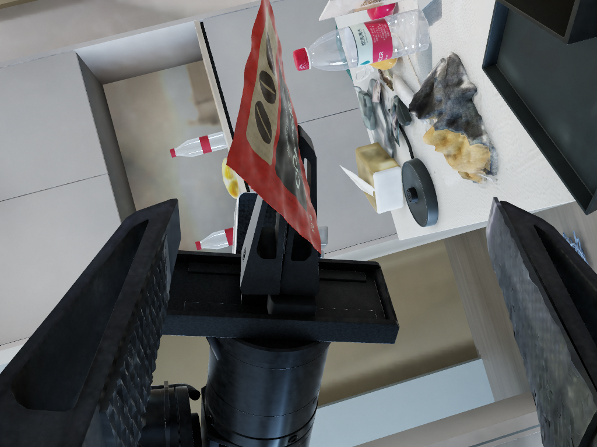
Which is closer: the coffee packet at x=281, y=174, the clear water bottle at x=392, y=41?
the coffee packet
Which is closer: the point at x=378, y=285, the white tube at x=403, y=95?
the point at x=378, y=285
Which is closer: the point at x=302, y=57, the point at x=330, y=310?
the point at x=330, y=310
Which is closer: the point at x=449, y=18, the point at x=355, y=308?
the point at x=355, y=308
